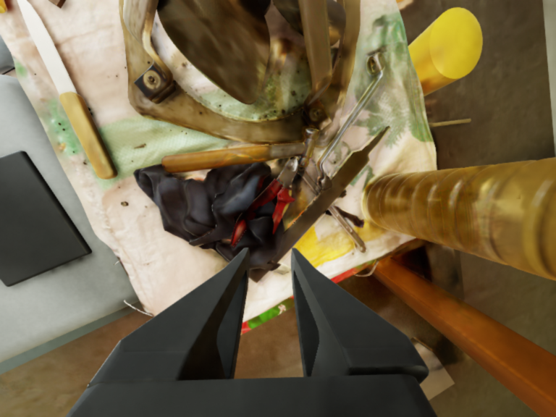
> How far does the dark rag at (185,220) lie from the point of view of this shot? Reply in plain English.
From the viewpoint of this photo, the dark rag at (185,220) is 20.7 centimetres away.
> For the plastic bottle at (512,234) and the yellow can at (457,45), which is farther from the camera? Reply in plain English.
Between the plastic bottle at (512,234) and the yellow can at (457,45), the greater distance from the camera belongs to the yellow can.
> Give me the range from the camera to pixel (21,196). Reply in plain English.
Pixel (21,196) has a depth from the camera of 27.9 centimetres.
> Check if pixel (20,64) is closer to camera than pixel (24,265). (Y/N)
Y
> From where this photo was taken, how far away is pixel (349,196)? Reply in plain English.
Seen from the camera, pixel (349,196) lies at a depth of 25.6 centimetres.
